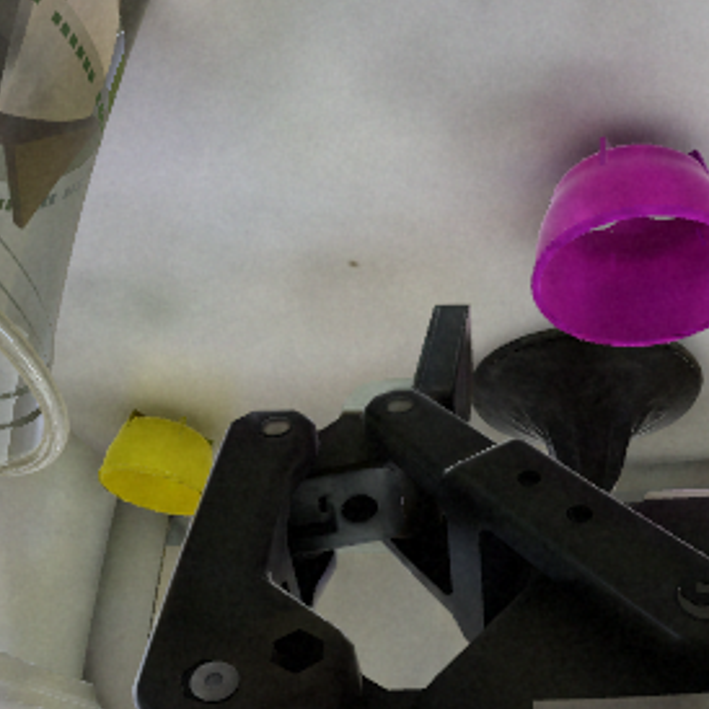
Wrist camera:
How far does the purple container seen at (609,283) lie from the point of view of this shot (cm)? 22.0 cm
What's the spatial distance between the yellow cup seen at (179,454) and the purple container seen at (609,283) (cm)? 22.1 cm
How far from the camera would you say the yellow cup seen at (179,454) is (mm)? 357 mm
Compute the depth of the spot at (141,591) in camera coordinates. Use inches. 16.2 in
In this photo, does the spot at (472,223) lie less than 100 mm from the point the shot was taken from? No
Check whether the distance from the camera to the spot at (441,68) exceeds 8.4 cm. Yes
